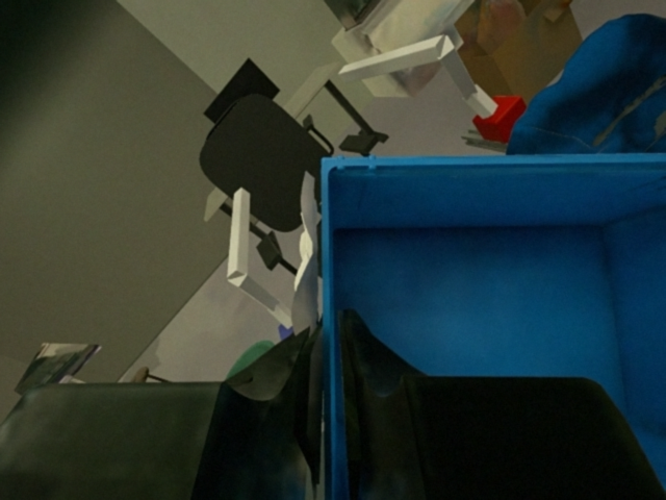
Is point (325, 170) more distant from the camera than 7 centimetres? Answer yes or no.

Yes.

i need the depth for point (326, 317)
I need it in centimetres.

11.9 centimetres.

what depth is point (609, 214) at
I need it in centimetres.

20.3 centimetres.

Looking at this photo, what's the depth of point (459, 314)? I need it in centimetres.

22.3 centimetres.

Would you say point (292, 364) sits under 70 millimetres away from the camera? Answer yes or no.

No.

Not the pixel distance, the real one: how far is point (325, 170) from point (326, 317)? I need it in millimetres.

54 millimetres.

